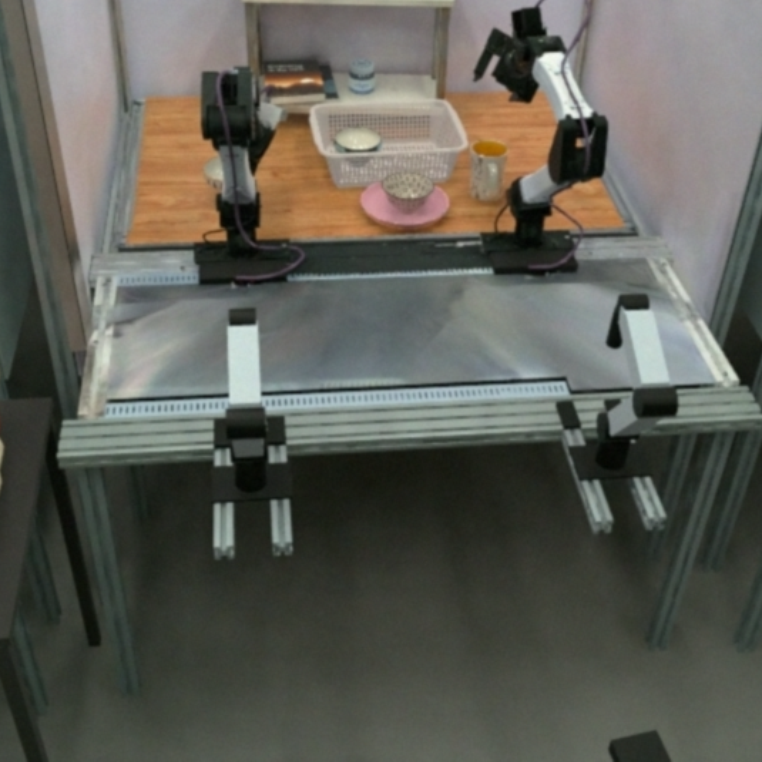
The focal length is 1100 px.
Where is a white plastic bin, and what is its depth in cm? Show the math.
Position in the image: (322, 126)
Opposite edges: (317, 146), (466, 138)
Size in pixels = sqrt((466 - 317)**2 + (146 - 138)**2) = 149 px
Real size ~ 34.7 cm
Distance from the camera = focal length * real size / size in pixels = 1100 * 34.7 / 149 = 256.2 cm
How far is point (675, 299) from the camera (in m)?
2.263
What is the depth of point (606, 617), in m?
2.569
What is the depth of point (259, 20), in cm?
277.4
